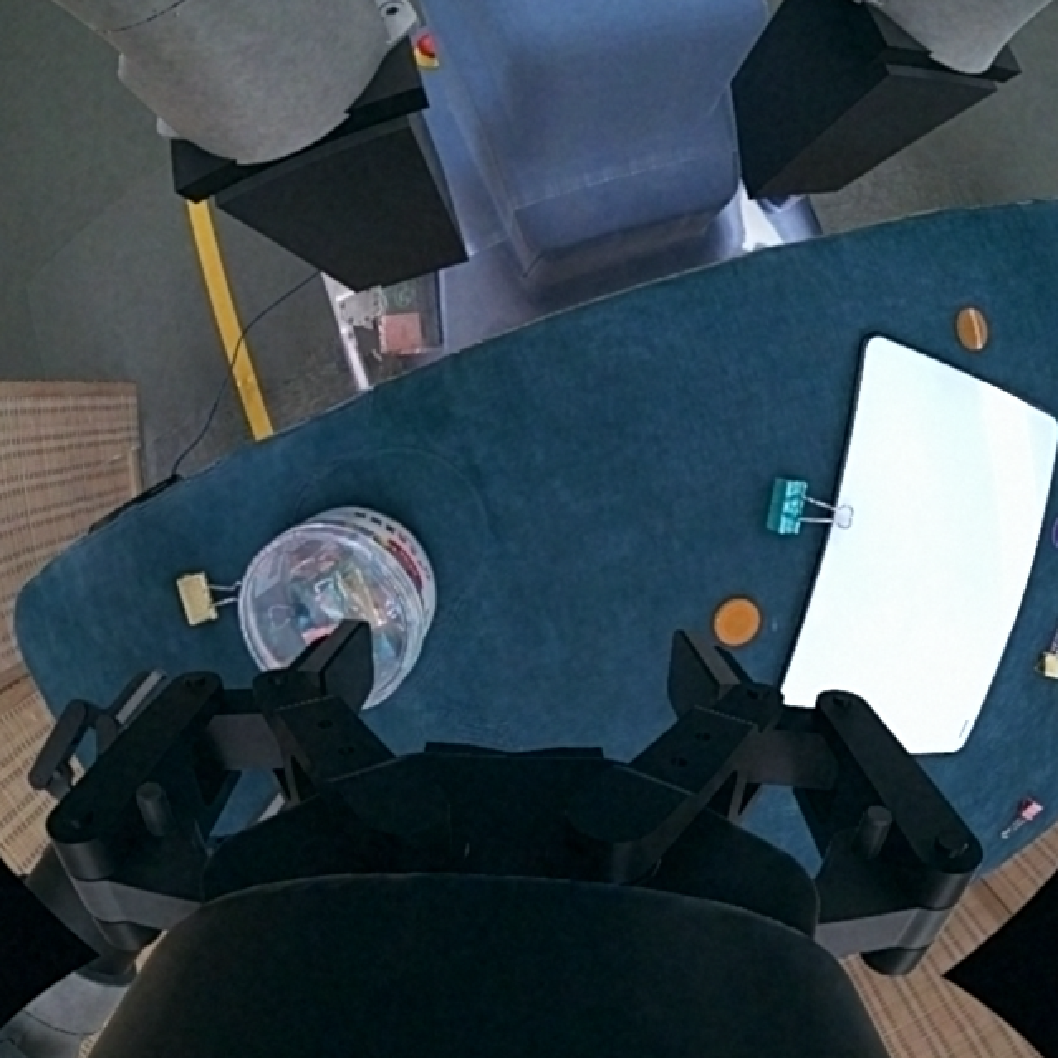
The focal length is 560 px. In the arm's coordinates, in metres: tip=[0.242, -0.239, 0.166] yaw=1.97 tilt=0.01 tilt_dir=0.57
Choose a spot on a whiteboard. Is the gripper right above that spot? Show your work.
Whiteboard: pixel (947, 517)
Spot straight below the gripper: (527, 528)
Error right in the picture: about 0.300 m
Error up in the picture: about 0.016 m
Picture right, in the arm's axes = (cos(yaw), sin(yaw)) = (cos(1.97), sin(1.97)) = (-0.389, 0.921)
Picture up, in the arm's axes = (-sin(yaw), cos(yaw)) = (-0.921, -0.389)
Move = error right * picture right + error up * picture up = 0.300 * (-0.389, 0.921) + 0.016 * (-0.921, -0.389) = (-0.131, 0.270) m
Goal = tip + move = (0.242, -0.239) + (-0.131, 0.270) = (0.111, 0.031) m
Length of the move = sqrt((-0.131)^2 + 0.270^2) = 0.300 m
Lined up (within 0.02 m)? 0.300 >= 0.02, so no
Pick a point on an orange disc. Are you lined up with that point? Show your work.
Orange disc: pixel (735, 620)
Spot straight below the gripper: (527, 528)
Error right in the picture: about 0.133 m
Error up in the picture: about -0.054 m
Picture right, in the arm's axes = (cos(yaw), sin(yaw)) = (cos(1.97), sin(1.97)) = (-0.389, 0.921)
Picture up, in the arm's axes = (-sin(yaw), cos(yaw)) = (-0.921, -0.389)
Move = error right * picture right + error up * picture up = 0.133 * (-0.389, 0.921) + (-0.054) * (-0.921, -0.389) = (-0.002, 0.143) m
Goal = tip + move = (0.242, -0.239) + (-0.002, 0.143) = (0.240, -0.096) m
Length of the move = sqrt((-0.002)^2 + 0.143^2) = 0.143 m
Lined up (within 0.02 m)? 0.143 >= 0.02, so no
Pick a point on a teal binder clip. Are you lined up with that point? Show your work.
Teal binder clip: pixel (782, 514)
Spot straight below the gripper: (527, 528)
Error right in the picture: about 0.153 m
Error up in the picture: about 0.016 m
Picture right, in the arm's axes = (cos(yaw), sin(yaw)) = (cos(1.97), sin(1.97)) = (-0.389, 0.921)
Picture up, in the arm's axes = (-sin(yaw), cos(yaw)) = (-0.921, -0.389)
Move = error right * picture right + error up * picture up = 0.153 * (-0.389, 0.921) + 0.016 * (-0.921, -0.389) = (-0.074, 0.135) m
Goal = tip + move = (0.242, -0.239) + (-0.074, 0.135) = (0.168, -0.104) m
Length of the move = sqrt((-0.074)^2 + 0.135^2) = 0.154 m
Lined up (within 0.02 m)? 0.154 >= 0.02, so no
